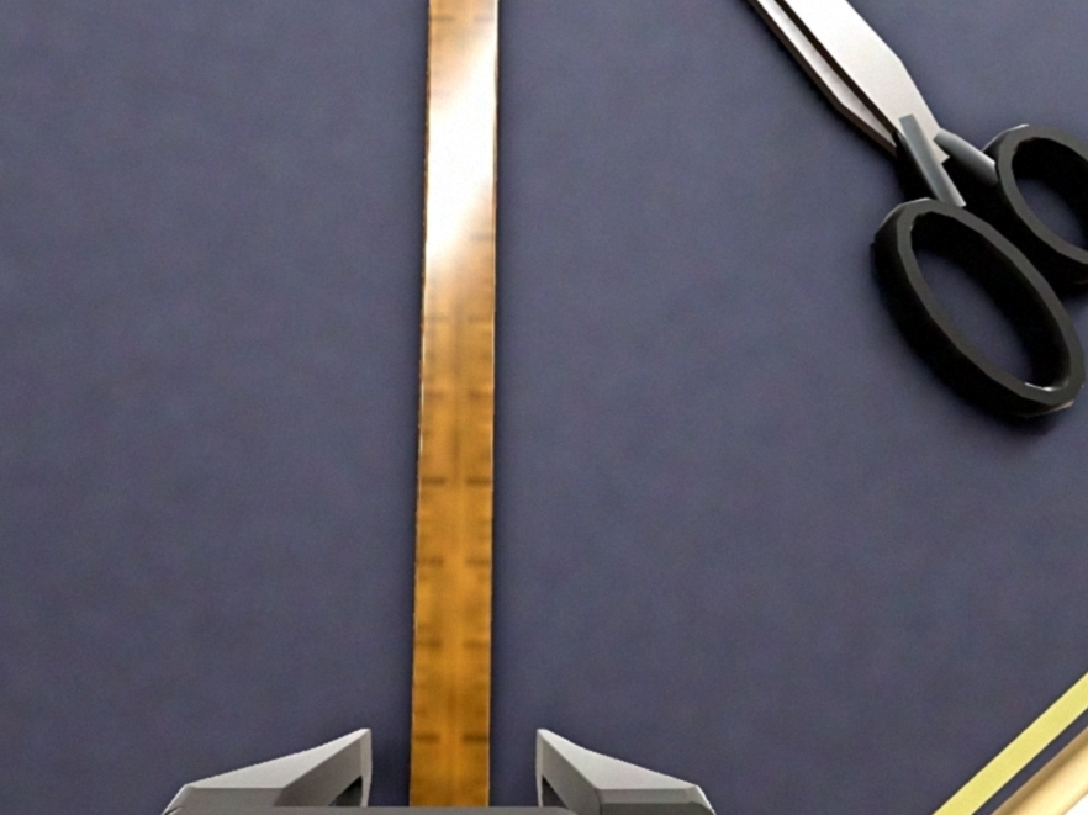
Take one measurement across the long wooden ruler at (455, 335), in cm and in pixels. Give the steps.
Actual size ≈ 2.3 cm
Edges: (420, 335), (494, 336)
Size in the image = √((494 − 420)² + (336 − 335)²) = 74 px
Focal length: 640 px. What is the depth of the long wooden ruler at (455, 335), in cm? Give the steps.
Distance from the camera = focal length × actual size / size in the image = 640 × 2.3 / 74 = 19.9 cm
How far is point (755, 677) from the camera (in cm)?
19.5
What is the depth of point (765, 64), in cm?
21.7
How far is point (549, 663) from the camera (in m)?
0.20
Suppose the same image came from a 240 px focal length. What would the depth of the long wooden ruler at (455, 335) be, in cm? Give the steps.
Distance from the camera = focal length × actual size / size in the image = 240 × 2.3 / 74 = 7.5 cm
